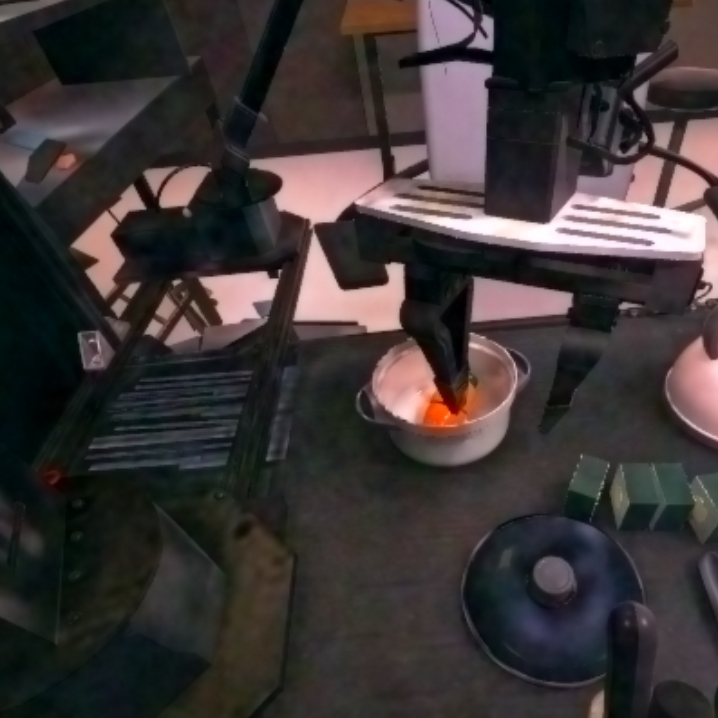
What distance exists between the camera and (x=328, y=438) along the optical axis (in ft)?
1.410

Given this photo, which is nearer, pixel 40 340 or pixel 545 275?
pixel 545 275

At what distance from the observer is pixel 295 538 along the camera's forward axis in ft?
1.156

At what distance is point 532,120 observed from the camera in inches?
7.21

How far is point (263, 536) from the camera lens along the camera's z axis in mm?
320

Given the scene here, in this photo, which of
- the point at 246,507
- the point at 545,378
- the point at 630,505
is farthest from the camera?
the point at 545,378

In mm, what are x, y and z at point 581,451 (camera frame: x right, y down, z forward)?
(190, 81, 357)

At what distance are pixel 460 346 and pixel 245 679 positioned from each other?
222mm

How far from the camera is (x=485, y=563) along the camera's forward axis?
0.285 metres

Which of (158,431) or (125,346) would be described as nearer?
(158,431)

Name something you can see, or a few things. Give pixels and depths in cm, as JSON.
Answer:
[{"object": "green sushi slice", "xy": [632, 494], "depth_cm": 27.5}, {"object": "dark blue pot lid", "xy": [545, 637], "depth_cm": 23.7}]

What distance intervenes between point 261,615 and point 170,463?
8.09 inches

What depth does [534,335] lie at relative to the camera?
490 millimetres

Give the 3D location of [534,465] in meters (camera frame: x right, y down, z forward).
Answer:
(0.148, 0.092, 0.356)

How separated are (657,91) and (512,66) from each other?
1943mm

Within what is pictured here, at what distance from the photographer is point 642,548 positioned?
277mm

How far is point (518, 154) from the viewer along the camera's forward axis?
0.191 metres

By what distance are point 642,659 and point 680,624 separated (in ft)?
0.598
